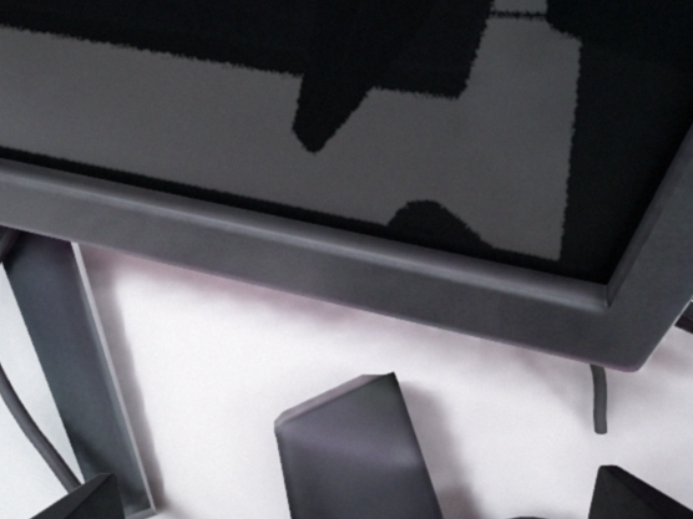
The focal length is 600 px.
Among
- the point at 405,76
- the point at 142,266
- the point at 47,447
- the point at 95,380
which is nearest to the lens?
the point at 405,76

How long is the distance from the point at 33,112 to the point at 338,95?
0.207 ft

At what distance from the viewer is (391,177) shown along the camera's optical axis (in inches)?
3.94

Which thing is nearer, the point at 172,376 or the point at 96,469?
the point at 96,469

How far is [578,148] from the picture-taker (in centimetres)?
8.6

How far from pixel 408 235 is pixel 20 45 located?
0.243ft

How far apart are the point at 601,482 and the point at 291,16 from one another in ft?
0.295

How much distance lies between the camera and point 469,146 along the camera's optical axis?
0.091 metres

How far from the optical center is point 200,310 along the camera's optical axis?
228 millimetres

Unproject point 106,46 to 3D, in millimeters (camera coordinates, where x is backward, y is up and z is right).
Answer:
(-97, 34, -39)

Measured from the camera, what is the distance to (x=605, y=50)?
7.4cm

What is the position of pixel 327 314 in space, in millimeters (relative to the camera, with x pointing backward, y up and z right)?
(-226, -21, -7)

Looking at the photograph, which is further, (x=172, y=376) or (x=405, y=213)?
(x=172, y=376)

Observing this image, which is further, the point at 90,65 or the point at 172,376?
the point at 172,376

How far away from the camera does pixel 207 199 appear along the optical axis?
11.9 centimetres

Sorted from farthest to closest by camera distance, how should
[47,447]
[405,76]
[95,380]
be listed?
[95,380], [47,447], [405,76]

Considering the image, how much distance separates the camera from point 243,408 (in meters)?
0.201

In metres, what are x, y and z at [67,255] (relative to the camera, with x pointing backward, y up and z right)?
(-0.226, 0.001, -0.105)

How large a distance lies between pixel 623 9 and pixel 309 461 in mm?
122

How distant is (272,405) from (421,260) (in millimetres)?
112

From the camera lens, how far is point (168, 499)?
18.2cm

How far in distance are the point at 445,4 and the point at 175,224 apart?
70 mm

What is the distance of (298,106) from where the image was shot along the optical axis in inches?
3.73
